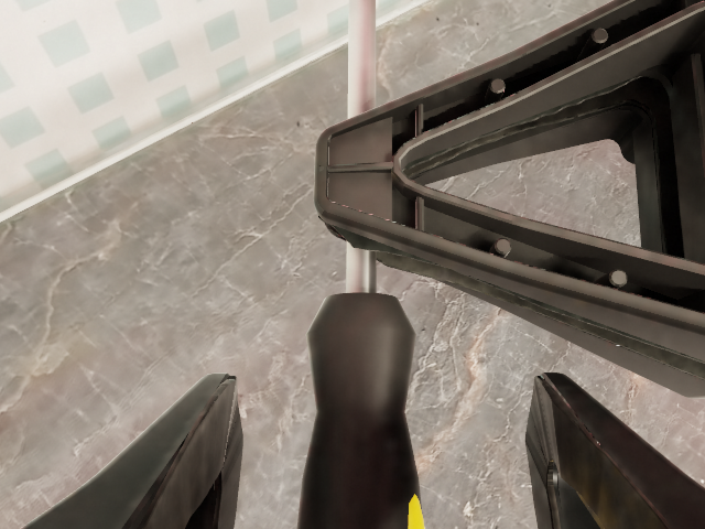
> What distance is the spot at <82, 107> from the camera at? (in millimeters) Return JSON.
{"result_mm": 520}
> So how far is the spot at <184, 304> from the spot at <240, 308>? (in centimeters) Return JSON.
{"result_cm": 4.2}
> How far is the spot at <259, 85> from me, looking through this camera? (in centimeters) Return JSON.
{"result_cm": 60.7}
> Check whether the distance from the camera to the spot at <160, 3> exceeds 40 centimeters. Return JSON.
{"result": true}
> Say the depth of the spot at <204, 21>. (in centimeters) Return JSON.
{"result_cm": 52.9}
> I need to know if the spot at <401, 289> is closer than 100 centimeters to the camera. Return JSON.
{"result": true}
